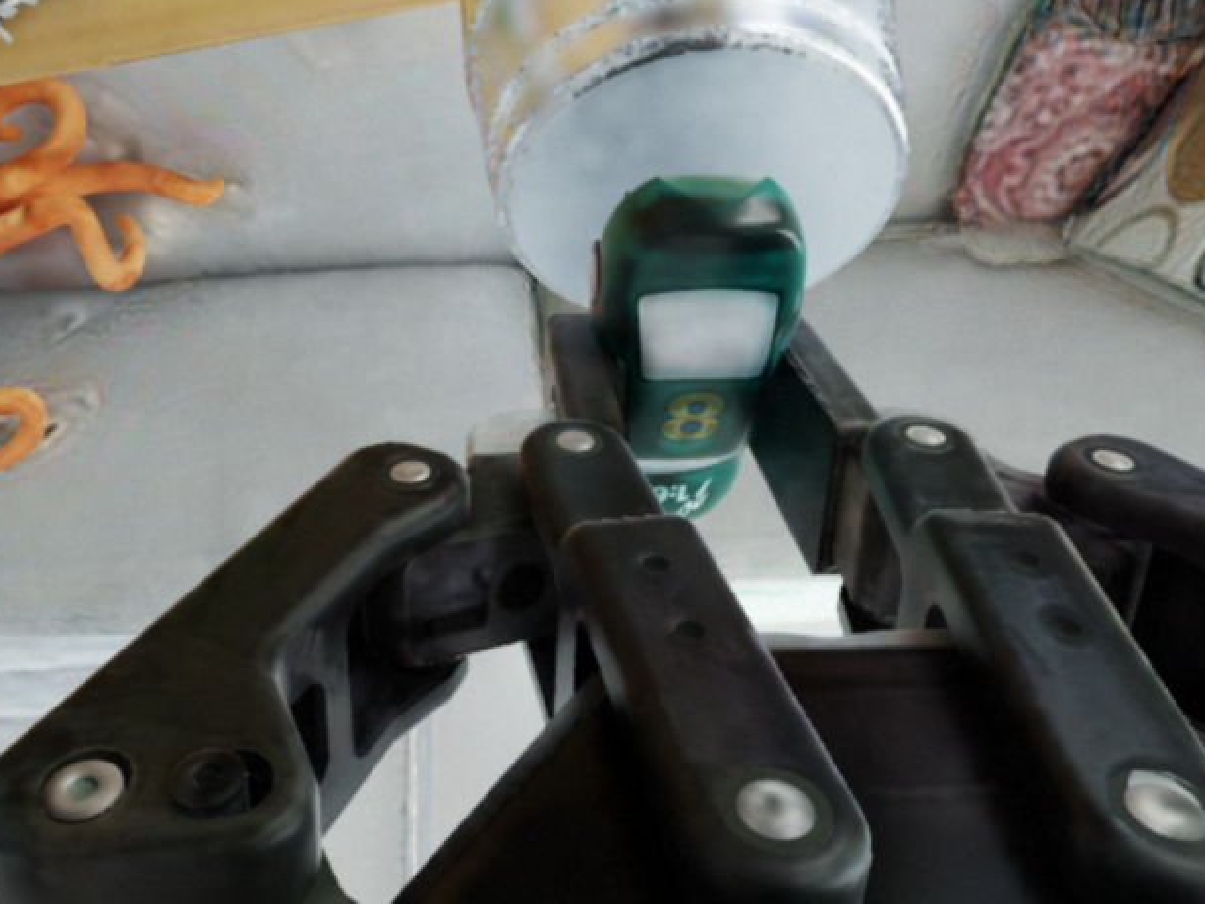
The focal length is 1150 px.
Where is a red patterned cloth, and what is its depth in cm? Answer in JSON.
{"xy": [1058, 160], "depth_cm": 119.2}
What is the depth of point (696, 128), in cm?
17.2
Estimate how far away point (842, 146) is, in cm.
17.5
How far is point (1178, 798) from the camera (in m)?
0.074
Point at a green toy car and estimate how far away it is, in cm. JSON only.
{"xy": [692, 403], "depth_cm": 15.4}
